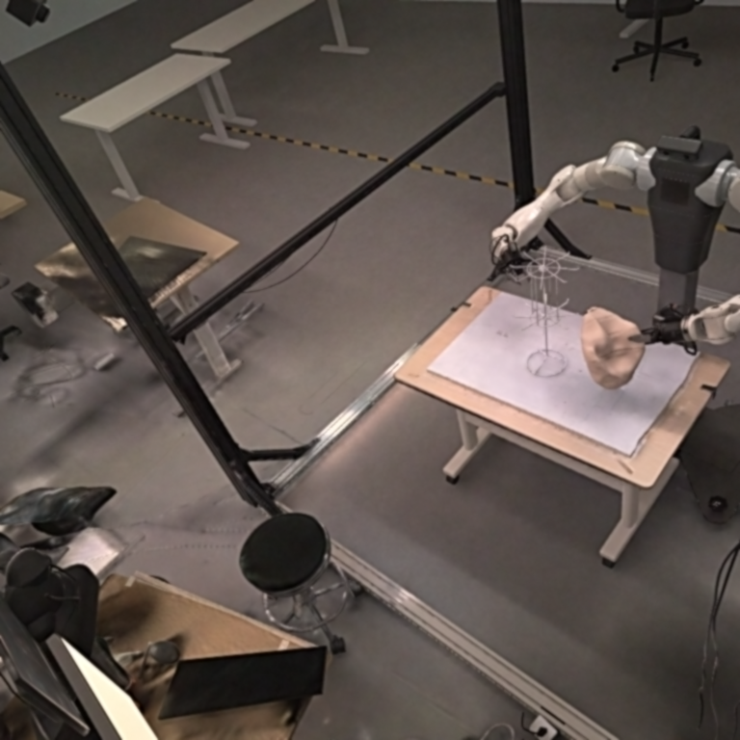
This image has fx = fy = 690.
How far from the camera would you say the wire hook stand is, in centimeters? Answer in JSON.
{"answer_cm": 218}
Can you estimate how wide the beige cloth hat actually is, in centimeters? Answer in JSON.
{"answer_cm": 19}
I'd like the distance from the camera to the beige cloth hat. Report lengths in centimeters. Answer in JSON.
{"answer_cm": 216}
